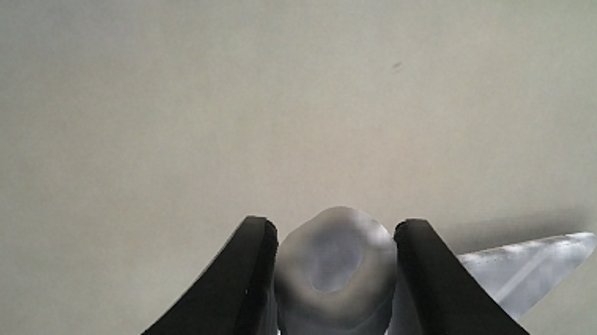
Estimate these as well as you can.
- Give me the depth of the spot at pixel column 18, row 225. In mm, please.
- Approximately 183 mm
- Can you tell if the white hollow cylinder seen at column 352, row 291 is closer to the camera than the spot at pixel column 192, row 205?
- Yes
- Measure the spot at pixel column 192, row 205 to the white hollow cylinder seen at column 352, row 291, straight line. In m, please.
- Approximately 0.115 m
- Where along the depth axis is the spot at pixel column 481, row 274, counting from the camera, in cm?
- Approximately 34.8 cm
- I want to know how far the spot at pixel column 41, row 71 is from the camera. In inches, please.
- Approximately 5.8 in
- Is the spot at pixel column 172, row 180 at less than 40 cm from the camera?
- Yes
